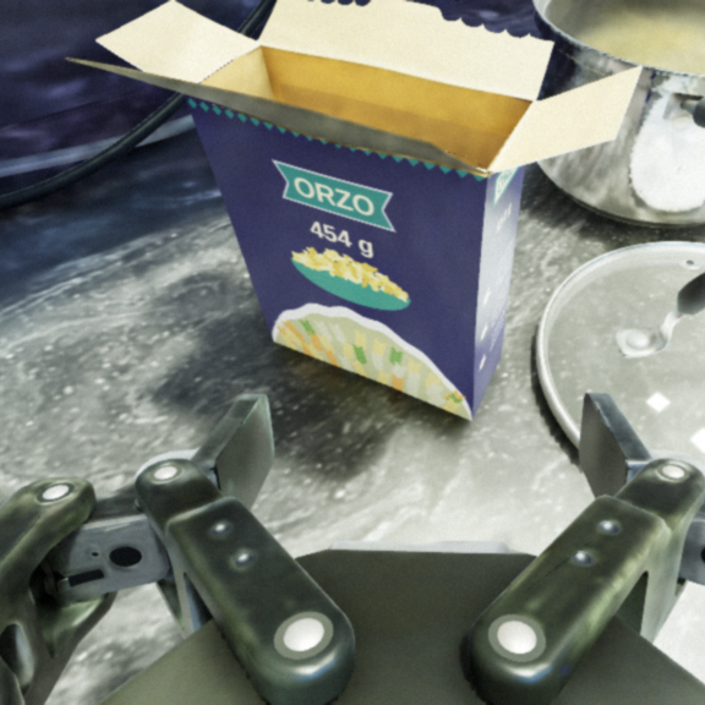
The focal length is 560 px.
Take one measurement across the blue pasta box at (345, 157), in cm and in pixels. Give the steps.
Physical size ~ 12.5 cm
Edge pixels: (111, 64), (517, 227)
Size in pixels = sqrt((517 - 111)**2 + (227 - 64)**2) = 437 px
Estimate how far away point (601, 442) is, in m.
0.137
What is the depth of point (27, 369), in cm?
27.2
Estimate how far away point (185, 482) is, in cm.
10.6
